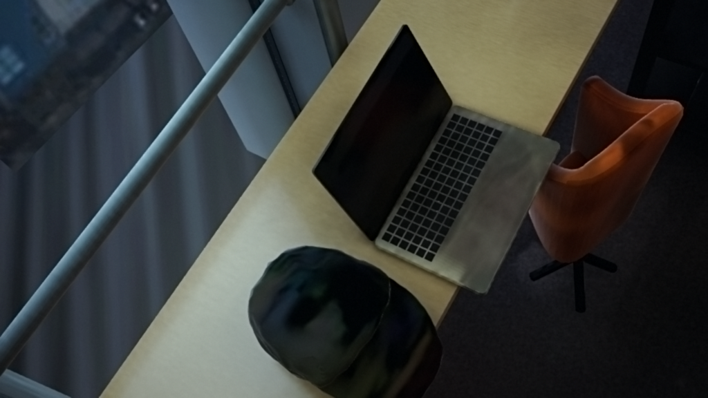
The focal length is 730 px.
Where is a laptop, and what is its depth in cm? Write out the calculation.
Pixel: (498, 178)
Edge pixels: (416, 169), (522, 222)
Span in the image = sqrt((522 - 416)^2 + (222 - 169)^2) = 119 px
True span: about 22.3 cm
Depth = focal length * true span / span in the image = 730 * 22.3 / 119 = 136.8 cm
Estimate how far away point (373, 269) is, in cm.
120.7
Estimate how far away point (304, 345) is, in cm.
114.3
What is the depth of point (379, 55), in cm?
154.8
